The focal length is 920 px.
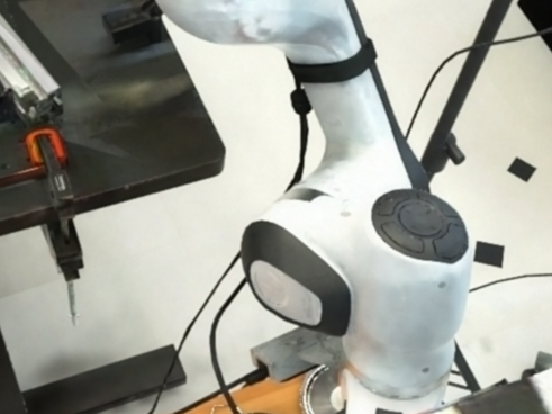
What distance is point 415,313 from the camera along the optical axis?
0.637 m

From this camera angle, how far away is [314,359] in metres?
0.766

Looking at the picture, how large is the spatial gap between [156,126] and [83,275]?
2.488ft

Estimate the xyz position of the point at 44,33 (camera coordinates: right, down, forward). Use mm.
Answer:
(-255, -191, 1024)

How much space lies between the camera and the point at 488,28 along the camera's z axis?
94.4 cm

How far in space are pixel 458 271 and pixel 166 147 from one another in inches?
16.22

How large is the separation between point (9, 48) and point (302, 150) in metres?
0.342

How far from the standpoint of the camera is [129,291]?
165.1 cm

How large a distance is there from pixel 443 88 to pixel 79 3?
1.142 meters

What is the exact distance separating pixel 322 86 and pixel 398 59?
1384 millimetres

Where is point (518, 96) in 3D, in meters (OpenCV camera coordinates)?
(0.533, -0.242, 2.047)

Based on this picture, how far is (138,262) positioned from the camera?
1688 millimetres

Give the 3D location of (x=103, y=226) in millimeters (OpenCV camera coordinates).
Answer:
(-324, 37, 1724)

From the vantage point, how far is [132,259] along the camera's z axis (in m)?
1.691

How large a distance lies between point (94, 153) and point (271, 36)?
1.182 feet

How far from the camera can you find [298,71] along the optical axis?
2.374ft

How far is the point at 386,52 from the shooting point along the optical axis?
6.812 ft

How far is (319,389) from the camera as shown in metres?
0.956
